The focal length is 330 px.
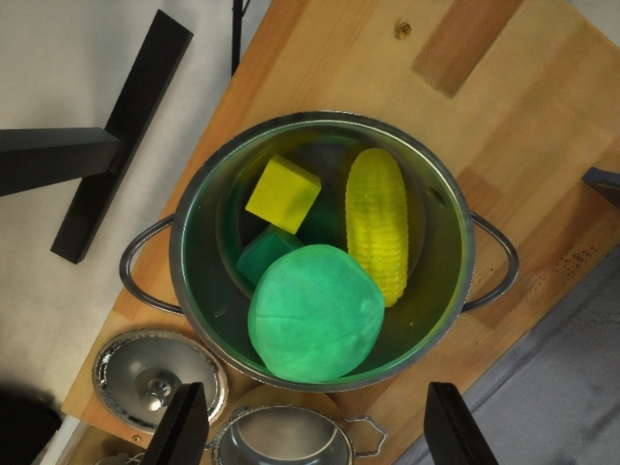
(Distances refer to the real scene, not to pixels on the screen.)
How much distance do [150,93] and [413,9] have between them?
660mm

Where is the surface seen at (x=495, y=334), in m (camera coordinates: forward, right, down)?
(0.228, 0.130, 0.071)

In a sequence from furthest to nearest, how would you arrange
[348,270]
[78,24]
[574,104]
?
[78,24], [574,104], [348,270]

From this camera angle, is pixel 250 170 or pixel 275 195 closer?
pixel 275 195

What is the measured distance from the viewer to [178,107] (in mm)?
719

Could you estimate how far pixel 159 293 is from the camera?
219 mm

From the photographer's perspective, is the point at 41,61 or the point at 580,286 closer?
the point at 580,286

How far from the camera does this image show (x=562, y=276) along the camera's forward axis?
0.702 ft

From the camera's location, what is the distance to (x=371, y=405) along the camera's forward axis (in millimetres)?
249

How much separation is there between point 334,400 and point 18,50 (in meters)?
0.919

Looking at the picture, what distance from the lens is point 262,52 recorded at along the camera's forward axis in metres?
0.173

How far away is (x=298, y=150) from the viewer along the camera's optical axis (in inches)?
7.37

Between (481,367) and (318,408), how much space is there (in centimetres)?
12.2

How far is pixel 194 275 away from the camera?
0.157 m

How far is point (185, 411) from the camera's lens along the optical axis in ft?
0.291

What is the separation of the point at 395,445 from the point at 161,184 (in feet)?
2.364

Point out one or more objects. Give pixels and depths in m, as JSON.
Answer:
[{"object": "light stand", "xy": [235, 56], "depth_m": 0.606}, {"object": "yellow corn", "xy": [369, 190], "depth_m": 0.161}, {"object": "green toy", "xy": [308, 308], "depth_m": 0.136}, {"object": "yellow block", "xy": [291, 200], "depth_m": 0.165}]

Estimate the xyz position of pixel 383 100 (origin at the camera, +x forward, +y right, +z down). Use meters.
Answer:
(0.180, 0.041, -0.073)
